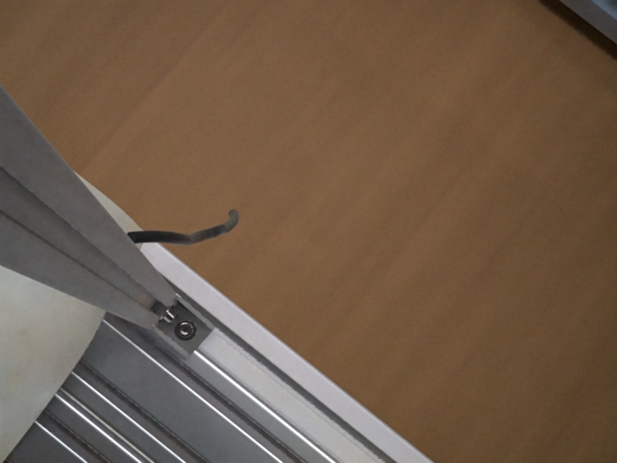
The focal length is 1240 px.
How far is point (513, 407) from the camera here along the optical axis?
160.4cm

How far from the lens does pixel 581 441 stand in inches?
63.21

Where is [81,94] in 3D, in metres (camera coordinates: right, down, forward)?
(-0.295, -0.177, 1.609)

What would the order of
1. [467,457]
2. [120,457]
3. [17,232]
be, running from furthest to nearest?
[467,457] > [120,457] > [17,232]

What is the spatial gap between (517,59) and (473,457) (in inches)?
20.88

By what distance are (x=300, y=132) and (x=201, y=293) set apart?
0.803m

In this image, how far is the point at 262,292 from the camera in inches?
62.77

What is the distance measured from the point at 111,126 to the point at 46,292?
0.797m

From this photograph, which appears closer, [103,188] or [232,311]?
[232,311]

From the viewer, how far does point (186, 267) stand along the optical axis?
848mm

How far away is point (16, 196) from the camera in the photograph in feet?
1.024

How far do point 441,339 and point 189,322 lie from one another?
814 millimetres

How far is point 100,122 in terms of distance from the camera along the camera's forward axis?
5.270 ft

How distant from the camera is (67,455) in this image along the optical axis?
2.702 ft

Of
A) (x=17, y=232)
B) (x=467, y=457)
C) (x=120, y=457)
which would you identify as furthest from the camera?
(x=467, y=457)

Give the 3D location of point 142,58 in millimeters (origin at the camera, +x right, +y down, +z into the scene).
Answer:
(-217, -226, 1623)

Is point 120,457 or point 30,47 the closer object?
point 120,457

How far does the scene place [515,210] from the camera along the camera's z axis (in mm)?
1641

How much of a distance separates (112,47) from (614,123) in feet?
2.215

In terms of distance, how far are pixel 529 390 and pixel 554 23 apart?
49.6 centimetres

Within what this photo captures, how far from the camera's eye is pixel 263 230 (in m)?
1.606

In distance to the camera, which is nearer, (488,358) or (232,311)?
(232,311)

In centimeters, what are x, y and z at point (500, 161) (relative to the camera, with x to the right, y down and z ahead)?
(25.5, -9.3, 164.9)
